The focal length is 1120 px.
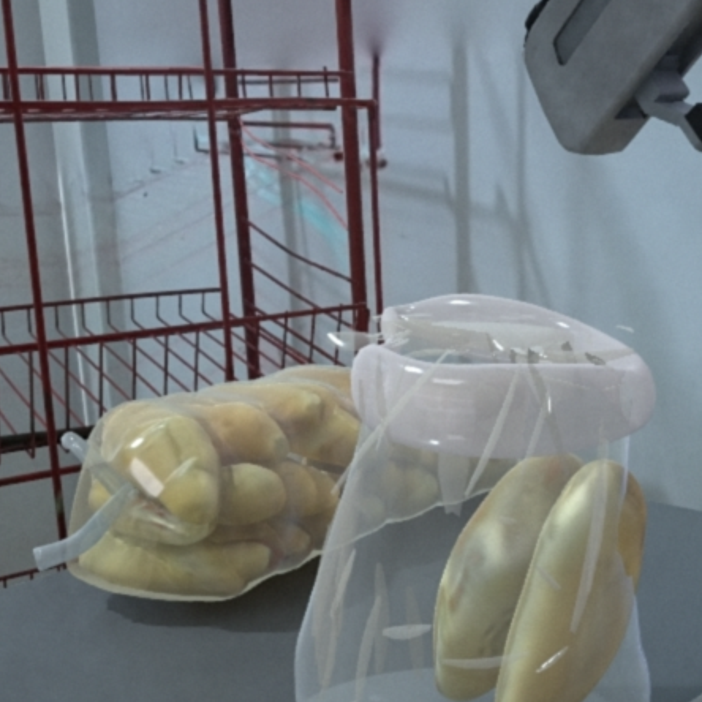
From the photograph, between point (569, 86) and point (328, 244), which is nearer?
point (569, 86)

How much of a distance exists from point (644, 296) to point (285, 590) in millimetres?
447

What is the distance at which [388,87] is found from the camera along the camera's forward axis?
122.7cm

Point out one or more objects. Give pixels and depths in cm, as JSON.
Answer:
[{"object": "clear plastic bag", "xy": [495, 525], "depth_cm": 49.7}]

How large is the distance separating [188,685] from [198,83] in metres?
1.001

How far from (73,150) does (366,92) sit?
59.6cm

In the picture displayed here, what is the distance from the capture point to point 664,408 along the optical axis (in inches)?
40.33

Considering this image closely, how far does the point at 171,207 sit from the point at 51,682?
992 millimetres

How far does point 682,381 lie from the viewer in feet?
3.300

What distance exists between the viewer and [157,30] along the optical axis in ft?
5.055

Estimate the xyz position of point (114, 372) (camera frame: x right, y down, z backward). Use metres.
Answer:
(-0.359, 0.032, -1.718)

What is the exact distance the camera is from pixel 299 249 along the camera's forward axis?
1386 millimetres

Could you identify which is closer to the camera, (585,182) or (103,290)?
(585,182)

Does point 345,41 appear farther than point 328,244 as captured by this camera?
No

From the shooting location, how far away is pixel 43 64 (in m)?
1.689

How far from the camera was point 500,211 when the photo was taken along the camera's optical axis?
1.135m

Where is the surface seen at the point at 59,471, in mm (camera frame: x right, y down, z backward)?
(-243, 101, -947)

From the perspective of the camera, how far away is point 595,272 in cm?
105.9
